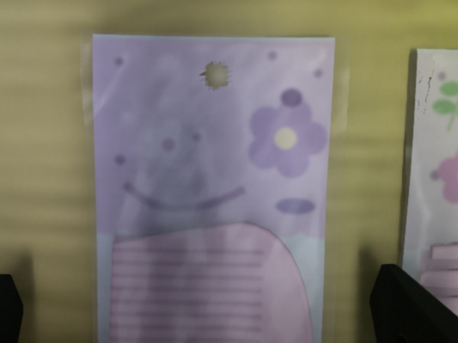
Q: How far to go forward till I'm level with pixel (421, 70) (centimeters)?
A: 3.2
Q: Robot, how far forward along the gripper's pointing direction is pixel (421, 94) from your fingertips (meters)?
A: 0.029
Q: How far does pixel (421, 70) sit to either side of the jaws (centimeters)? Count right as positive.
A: 5.4
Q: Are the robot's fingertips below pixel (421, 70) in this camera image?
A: yes
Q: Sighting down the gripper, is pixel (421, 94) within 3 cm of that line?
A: no
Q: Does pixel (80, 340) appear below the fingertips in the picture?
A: yes
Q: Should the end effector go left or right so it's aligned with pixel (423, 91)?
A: right
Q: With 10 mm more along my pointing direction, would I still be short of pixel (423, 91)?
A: yes
